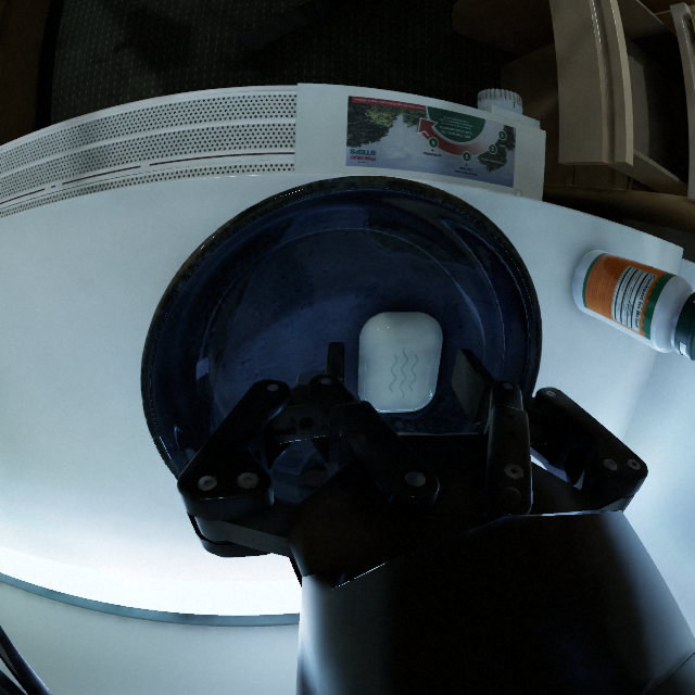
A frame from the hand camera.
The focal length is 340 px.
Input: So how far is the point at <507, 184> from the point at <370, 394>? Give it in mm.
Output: 318 millimeters
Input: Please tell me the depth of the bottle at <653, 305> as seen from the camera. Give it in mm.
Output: 143 millimeters
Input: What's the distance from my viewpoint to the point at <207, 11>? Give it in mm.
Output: 563 millimeters
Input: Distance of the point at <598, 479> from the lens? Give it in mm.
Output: 77 millimeters
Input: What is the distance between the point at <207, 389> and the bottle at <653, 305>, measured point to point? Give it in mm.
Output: 256 millimeters
